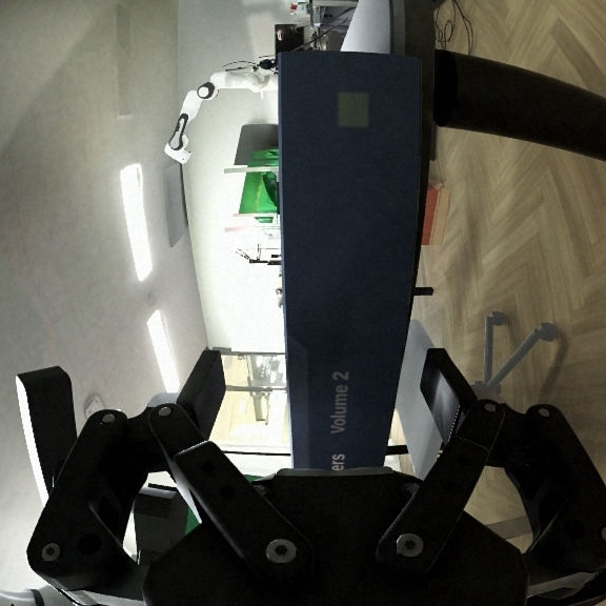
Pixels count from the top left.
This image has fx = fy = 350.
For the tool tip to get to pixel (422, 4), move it 0.039 meters right, 0.154 meters up and 0.006 meters forward.
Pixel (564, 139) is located 0.168 meters from the end effector's fingertips.
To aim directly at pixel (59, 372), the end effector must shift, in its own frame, down.
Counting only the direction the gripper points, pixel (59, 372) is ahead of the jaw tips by 0.045 meters.
